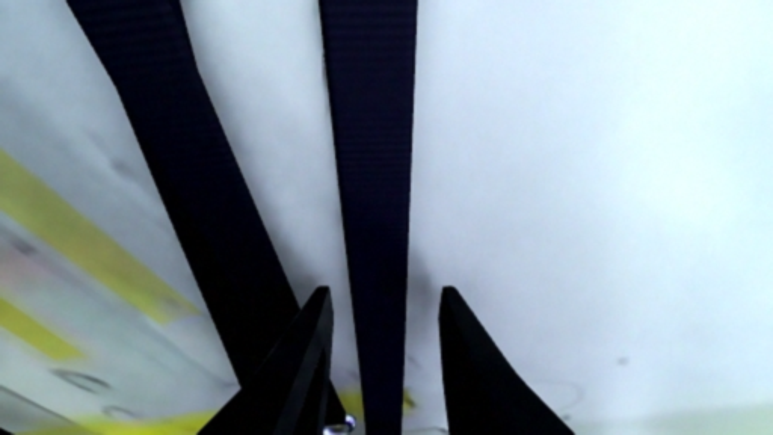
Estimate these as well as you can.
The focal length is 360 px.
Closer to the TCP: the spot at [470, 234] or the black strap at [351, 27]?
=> spot at [470, 234]
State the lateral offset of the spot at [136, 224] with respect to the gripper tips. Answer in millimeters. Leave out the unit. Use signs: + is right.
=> -64
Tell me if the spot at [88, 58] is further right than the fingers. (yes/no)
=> No.
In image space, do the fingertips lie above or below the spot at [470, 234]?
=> Below.
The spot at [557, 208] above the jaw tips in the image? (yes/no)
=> Yes.
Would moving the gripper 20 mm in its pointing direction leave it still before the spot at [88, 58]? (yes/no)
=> No.
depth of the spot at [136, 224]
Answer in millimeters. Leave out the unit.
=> 93
